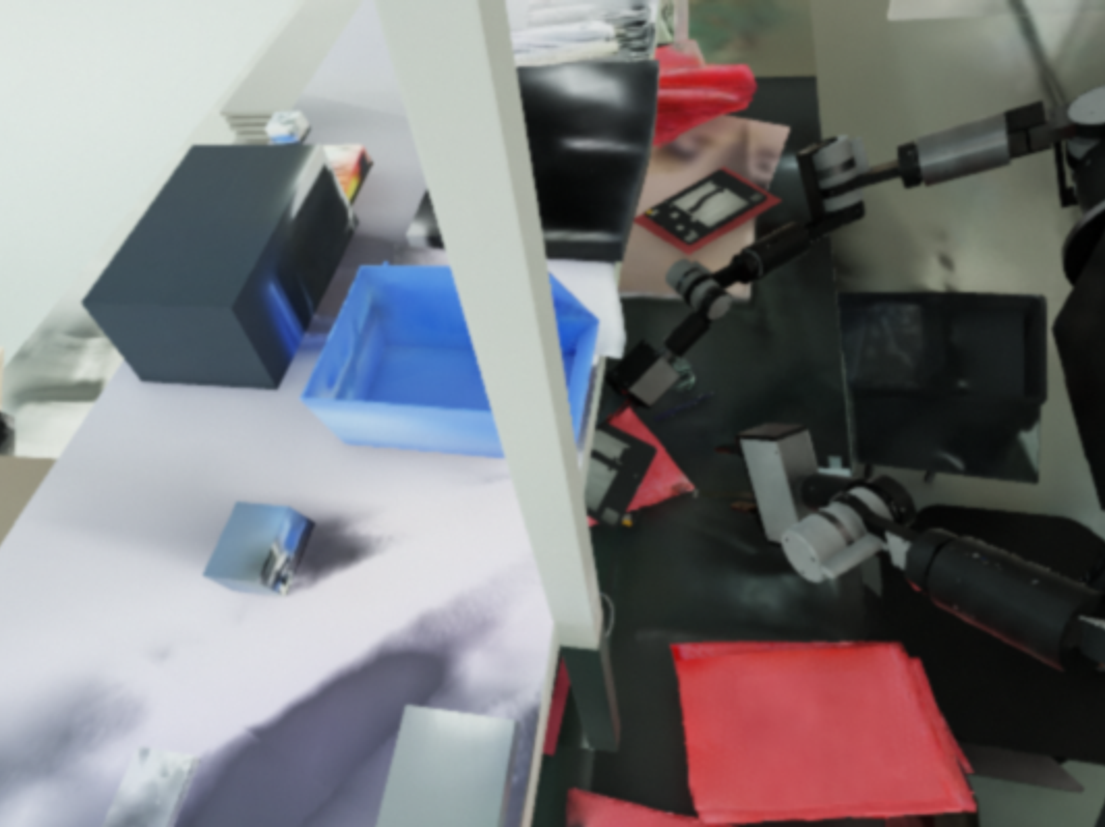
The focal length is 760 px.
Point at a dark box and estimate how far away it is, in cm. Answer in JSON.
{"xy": [222, 295], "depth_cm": 88.8}
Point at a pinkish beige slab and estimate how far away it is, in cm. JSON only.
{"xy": [741, 150], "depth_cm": 192.4}
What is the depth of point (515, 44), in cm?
134.1
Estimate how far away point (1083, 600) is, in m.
0.517
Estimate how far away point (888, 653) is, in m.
1.001
